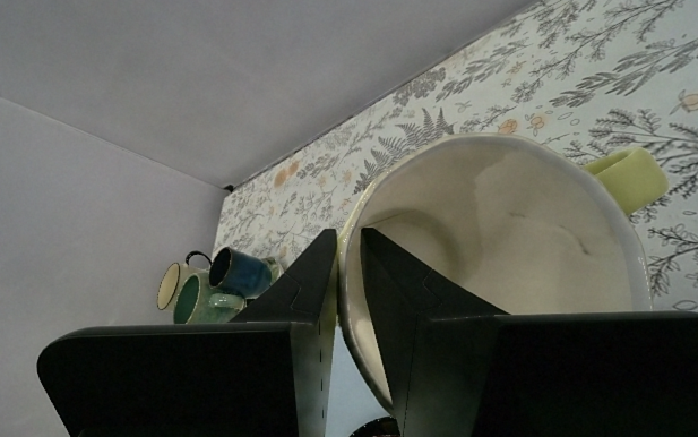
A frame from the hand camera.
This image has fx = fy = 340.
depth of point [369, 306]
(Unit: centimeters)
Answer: 10 centimeters.
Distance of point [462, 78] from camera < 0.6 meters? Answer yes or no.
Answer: yes
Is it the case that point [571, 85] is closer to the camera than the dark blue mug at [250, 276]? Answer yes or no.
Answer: yes
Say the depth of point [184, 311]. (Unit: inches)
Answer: 23 inches, roughly.
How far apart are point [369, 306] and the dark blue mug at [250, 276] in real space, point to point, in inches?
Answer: 17 inches
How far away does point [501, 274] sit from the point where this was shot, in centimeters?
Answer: Roughly 16 centimeters from the viewpoint.
